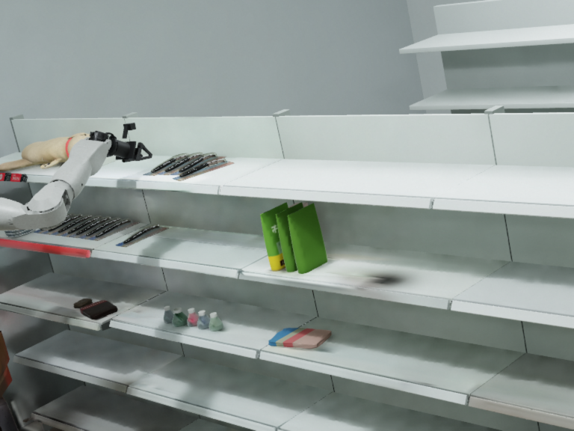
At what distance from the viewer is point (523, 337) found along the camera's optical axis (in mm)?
3375

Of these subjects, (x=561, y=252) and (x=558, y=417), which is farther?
(x=561, y=252)

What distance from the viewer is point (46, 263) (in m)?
5.55

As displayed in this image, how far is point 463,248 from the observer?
3.43 metres

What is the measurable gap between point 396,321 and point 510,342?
0.46 metres

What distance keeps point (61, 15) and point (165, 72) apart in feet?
2.28

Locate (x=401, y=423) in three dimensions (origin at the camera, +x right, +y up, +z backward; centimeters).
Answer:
(38.9, -70.2, -376.2)

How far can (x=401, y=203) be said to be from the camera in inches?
122.22

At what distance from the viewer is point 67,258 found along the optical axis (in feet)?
17.02

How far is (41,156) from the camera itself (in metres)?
4.62

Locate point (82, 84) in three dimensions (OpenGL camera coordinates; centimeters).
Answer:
(-103.8, 66.2, -564.0)

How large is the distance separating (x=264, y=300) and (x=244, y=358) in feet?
1.13

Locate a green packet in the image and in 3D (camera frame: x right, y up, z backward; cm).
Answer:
(306, 228), at (6.4, -4.2, -358.1)

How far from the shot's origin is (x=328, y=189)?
3.35 meters

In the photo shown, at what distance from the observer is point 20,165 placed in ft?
15.39

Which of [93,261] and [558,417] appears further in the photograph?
[93,261]

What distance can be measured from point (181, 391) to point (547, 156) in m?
1.94

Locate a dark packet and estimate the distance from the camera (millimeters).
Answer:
[106,310], 4538 millimeters

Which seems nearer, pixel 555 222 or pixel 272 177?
pixel 555 222
